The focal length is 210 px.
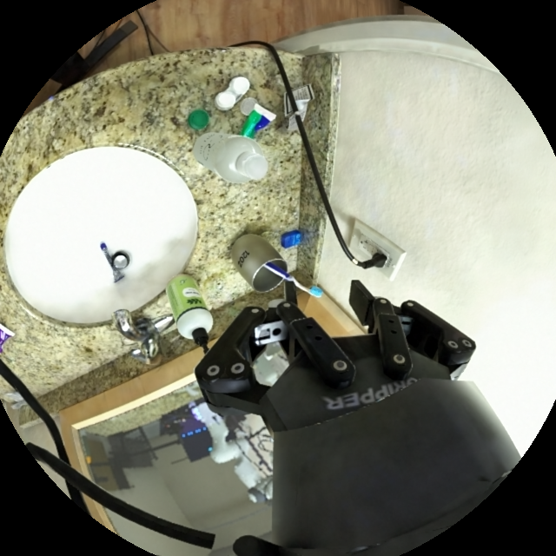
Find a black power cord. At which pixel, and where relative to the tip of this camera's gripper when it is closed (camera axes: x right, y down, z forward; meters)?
(381, 258), offset (0.139, -0.042, 0.154)

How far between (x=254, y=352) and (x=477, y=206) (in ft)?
0.96

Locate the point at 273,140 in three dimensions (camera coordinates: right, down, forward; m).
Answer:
(-0.009, -0.250, 0.322)

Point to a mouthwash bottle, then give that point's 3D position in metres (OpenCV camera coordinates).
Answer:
(209,152), at (-0.079, -0.146, 0.204)

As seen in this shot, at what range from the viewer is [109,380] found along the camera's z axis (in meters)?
0.36

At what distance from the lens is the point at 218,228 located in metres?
0.38

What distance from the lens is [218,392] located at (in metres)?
0.07

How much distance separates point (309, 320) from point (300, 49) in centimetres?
45.6

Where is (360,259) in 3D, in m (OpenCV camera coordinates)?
(0.167, -0.038, 0.397)

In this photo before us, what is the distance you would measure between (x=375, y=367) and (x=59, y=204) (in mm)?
522

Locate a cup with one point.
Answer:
[248,262]

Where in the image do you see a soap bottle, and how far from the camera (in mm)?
(195,314), 327 mm

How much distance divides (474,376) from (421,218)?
0.30 meters

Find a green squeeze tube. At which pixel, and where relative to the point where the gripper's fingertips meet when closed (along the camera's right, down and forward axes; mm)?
(261, 116), offset (-61, -264, 93)

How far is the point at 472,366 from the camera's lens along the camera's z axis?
0.23m

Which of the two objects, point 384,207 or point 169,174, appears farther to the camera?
point 169,174

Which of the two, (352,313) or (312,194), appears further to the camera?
(352,313)

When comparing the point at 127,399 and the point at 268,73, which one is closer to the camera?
the point at 268,73

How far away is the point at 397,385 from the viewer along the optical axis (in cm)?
6.3

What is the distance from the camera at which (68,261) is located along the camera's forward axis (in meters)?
0.31

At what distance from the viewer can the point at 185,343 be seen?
45.2 cm

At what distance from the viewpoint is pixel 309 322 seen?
0.10 metres
